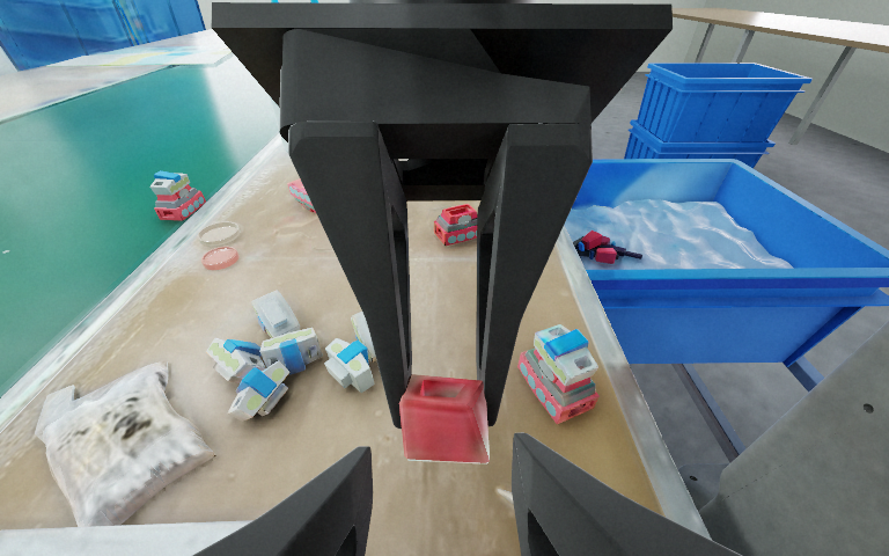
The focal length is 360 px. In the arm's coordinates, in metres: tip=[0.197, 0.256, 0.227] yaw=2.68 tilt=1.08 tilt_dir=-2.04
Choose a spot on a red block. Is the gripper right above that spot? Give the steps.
Red block: pixel (448, 425)
Spot straight below the gripper: below the picture
Gap right in the picture ≈ 0.001 m
Gap up in the picture ≈ 0.011 m
Picture right, in the arm's axes = (cos(yaw), sin(yaw)) = (cos(2.68), sin(2.68)) = (-0.895, 0.445)
Picture up, in the arm's axes = (-sin(yaw), cos(yaw)) = (-0.445, -0.895)
Move = gap right × picture right + gap up × picture up = 0.001 × (-0.895, 0.445) + 0.011 × (-0.445, -0.895) = (-0.006, -0.009) m
New position = tip + move = (0.197, 0.256) + (-0.006, -0.009) = (0.191, 0.247) m
Distance to move = √((-0.006)² + (-0.009)²) = 0.011 m
Lined up (within 0.02 m)? 0.011 < 0.02, so yes
